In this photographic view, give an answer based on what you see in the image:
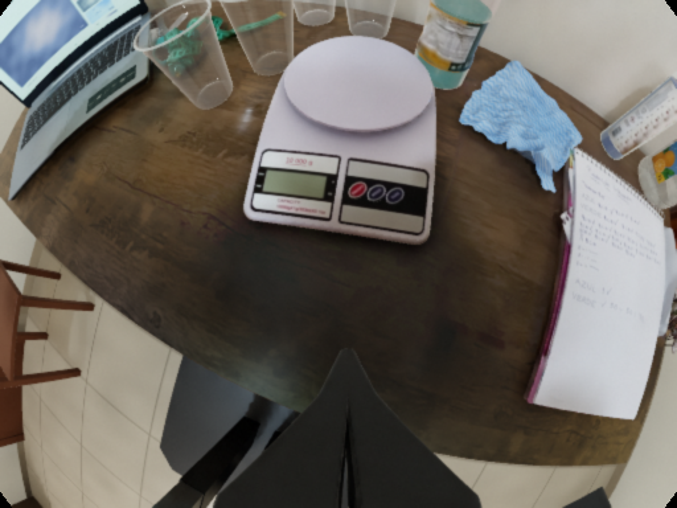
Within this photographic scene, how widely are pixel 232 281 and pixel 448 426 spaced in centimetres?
22.8

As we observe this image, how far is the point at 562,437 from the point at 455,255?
0.241m

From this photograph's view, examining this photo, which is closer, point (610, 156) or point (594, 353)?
point (594, 353)

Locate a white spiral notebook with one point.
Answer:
(577, 369)

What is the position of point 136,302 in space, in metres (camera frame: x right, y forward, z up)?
(-0.199, 0.230, -0.048)

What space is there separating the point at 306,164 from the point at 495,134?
0.649ft

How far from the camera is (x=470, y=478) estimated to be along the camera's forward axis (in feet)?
2.670

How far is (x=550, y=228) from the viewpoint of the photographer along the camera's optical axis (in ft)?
0.768

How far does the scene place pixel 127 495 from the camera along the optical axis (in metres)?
0.790

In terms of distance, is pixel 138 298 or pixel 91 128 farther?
pixel 91 128

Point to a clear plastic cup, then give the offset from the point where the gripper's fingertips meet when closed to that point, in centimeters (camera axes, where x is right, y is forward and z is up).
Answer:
(193, 62), offset (-13.4, 8.8, 21.3)

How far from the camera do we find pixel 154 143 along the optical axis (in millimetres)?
264

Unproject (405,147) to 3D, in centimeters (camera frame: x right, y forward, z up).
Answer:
(5.6, 22.5, 9.0)

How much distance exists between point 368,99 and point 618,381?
0.388 metres

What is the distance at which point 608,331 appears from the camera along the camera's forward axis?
0.189 metres

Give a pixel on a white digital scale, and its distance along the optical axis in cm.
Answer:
(355, 173), 22.5 cm

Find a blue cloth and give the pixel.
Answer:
(529, 132)

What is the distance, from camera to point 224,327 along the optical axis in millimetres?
225

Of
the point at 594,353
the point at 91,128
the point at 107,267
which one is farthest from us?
the point at 91,128

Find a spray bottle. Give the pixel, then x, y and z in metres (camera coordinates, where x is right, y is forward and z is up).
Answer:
(622, 136), at (0.365, 0.213, 0.151)

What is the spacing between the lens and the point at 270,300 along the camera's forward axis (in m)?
0.228

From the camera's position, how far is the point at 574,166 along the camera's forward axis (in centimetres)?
22.5
